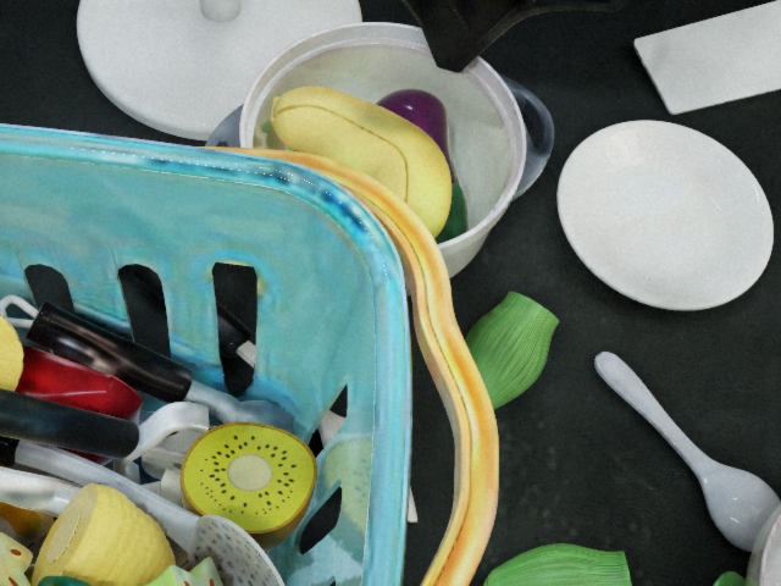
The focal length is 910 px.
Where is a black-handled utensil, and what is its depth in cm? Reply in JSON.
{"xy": [153, 371], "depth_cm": 32.2}
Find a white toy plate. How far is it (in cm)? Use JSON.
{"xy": [705, 231], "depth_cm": 42.7}
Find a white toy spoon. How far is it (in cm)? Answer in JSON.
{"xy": [738, 490], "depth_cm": 36.5}
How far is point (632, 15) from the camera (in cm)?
48.8
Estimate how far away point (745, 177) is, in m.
0.432
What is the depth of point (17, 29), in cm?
44.6
